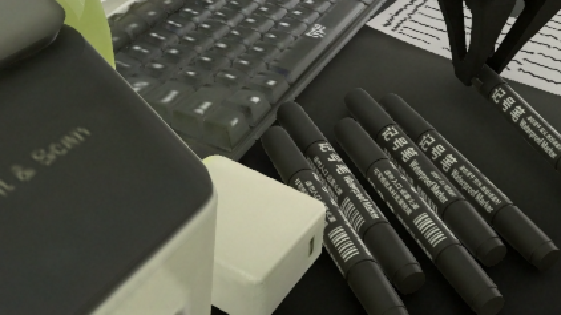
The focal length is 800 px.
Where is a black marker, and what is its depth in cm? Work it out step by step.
Location: (487, 84)
Endpoints: (479, 92), (496, 73)
Size in the image = √((496 − 479)² + (92 − 73)²) = 25 px
Actual size ≈ 1.5 cm
Depth = focal length × actual size ÷ size in the image = 800 × 1.5 ÷ 25 = 48.0 cm
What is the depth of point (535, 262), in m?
0.36
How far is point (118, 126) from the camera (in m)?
0.20
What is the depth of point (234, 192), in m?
0.34
